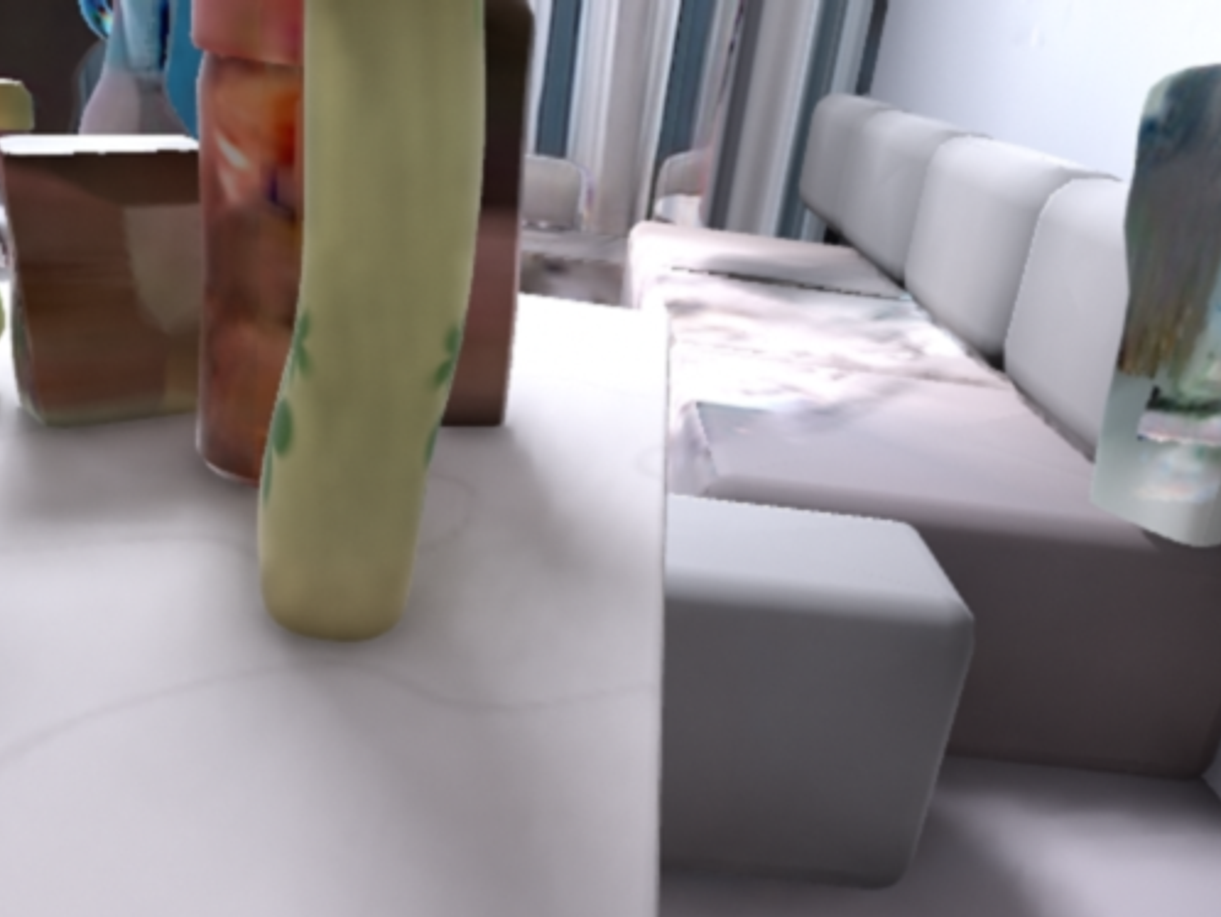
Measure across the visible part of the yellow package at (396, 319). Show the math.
True size ≈ 4.9 cm
Edge pixels: (296, 310), (462, 326)
Size in pixels = √((462 − 296)² + (326 − 310)²) = 167 px
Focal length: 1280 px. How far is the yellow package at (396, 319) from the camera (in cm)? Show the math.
Depth = focal length × true size ÷ size in pixels = 1280 × 4.9 ÷ 167 = 37.6 cm
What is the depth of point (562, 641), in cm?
43.2
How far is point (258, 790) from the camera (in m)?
0.332
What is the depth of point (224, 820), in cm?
31.9
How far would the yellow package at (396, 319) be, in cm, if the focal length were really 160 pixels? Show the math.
Depth = focal length × true size ÷ size in pixels = 160 × 4.9 ÷ 167 = 4.7 cm
